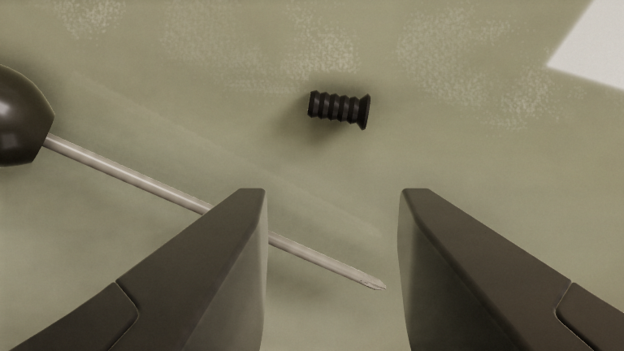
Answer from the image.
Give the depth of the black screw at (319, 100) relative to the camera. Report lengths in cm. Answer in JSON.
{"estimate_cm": 10.9}
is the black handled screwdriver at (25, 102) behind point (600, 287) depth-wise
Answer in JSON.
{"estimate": false}
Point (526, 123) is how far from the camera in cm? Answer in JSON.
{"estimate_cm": 11.7}
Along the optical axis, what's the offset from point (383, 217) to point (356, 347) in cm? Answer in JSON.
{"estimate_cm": 3.9}
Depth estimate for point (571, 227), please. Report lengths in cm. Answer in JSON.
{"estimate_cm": 13.8}
